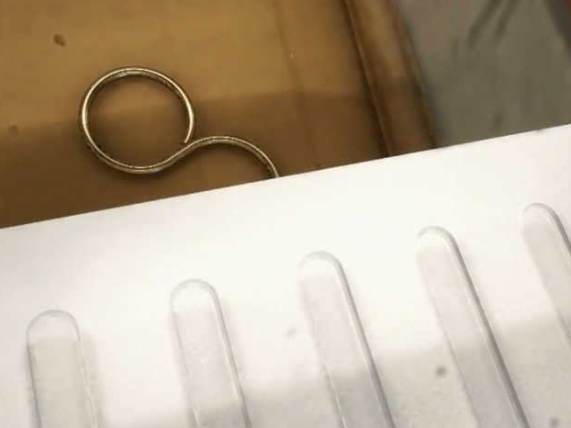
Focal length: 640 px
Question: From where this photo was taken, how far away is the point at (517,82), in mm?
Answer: About 162mm.

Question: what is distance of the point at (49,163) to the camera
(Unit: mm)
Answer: About 197mm.

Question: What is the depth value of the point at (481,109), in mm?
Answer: About 179mm.

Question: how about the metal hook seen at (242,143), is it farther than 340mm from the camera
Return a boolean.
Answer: False

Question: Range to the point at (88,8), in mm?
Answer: About 213mm.

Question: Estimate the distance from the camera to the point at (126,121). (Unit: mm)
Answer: About 206mm.

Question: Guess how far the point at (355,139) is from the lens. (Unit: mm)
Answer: About 219mm.

